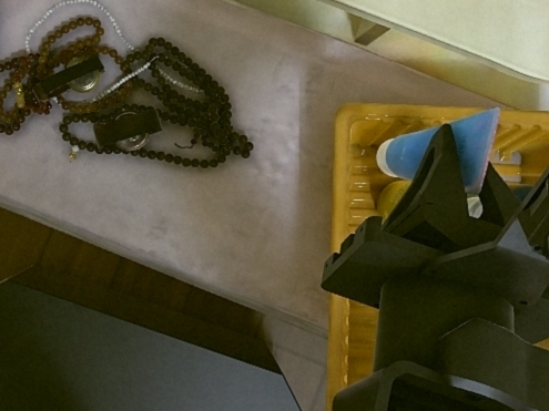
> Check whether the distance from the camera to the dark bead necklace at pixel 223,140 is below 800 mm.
yes
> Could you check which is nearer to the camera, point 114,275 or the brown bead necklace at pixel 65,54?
That would be the brown bead necklace at pixel 65,54.
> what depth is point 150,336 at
It's about 1046 mm away.
